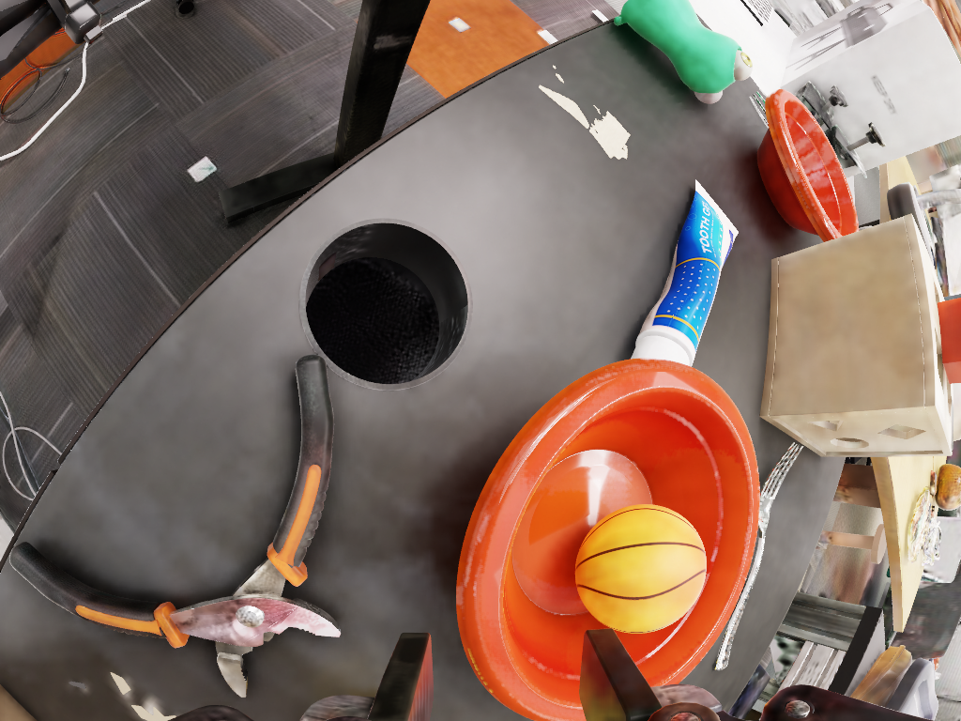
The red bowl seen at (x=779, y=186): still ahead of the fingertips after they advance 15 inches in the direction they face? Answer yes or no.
no
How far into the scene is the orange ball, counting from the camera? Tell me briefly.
5.9 inches from the camera.
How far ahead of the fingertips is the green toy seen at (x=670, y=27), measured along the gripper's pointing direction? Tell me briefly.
4.4 inches or so.
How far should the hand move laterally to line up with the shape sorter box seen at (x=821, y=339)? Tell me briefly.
Just about 9.4 inches right.
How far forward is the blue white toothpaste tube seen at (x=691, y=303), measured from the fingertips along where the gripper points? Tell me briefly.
Something like 4.2 inches.
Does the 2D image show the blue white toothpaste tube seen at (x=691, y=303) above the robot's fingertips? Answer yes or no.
Yes.
